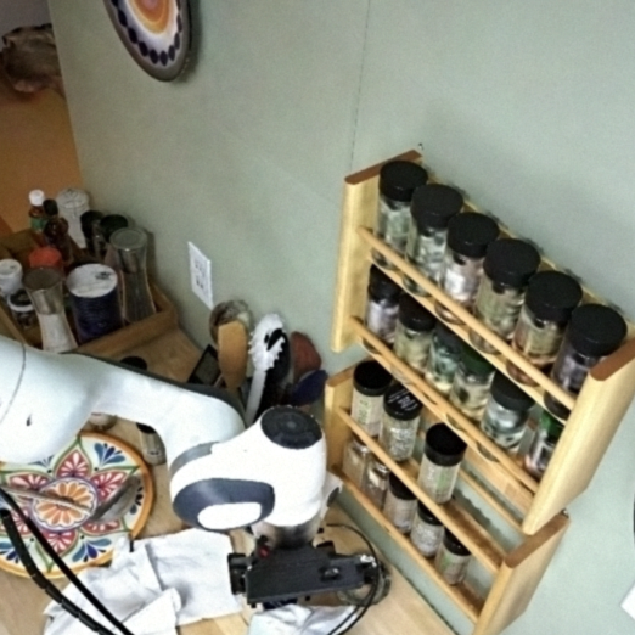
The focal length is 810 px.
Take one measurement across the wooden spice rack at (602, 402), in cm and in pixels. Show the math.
True size ≈ 33.7 cm
Edge pixels: (339, 246), (610, 443)
Size in pixels = √((610 − 339)² + (443 − 246)²) = 335 px
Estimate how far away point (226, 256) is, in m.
1.30
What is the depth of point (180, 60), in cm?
106.8
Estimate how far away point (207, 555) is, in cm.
125.7
